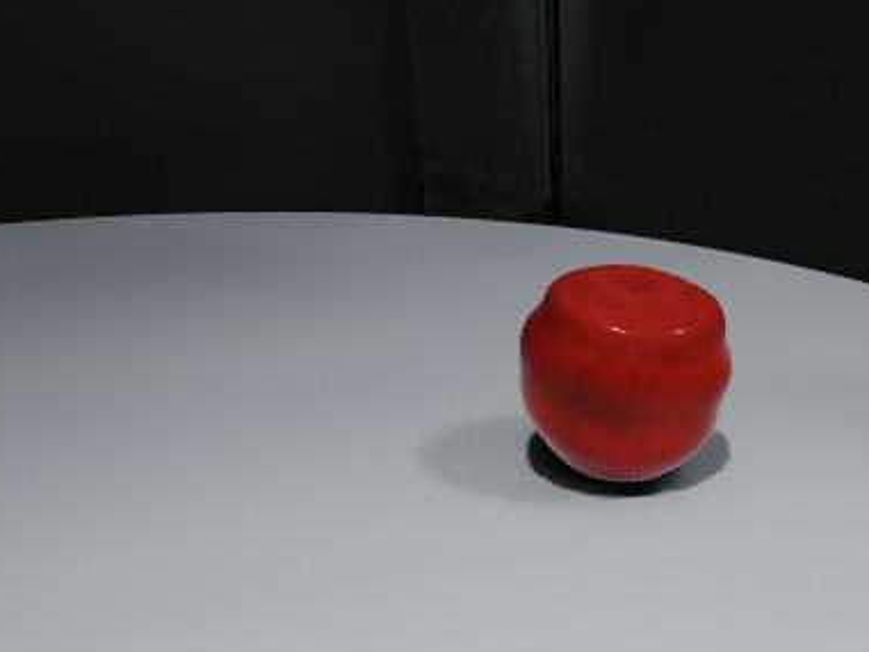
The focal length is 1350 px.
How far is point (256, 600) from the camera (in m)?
0.423
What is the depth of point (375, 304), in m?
0.684
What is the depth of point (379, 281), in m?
0.718
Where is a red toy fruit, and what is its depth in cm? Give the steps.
Position in the image: (623, 359)
Opposite edges: (626, 264), (626, 481)
Size in the image = 481 - 264 = 217 px
Real size ~ 7.7 cm
Distance = focal length * real size / size in the image = 1350 * 7.7 / 217 = 47.9 cm
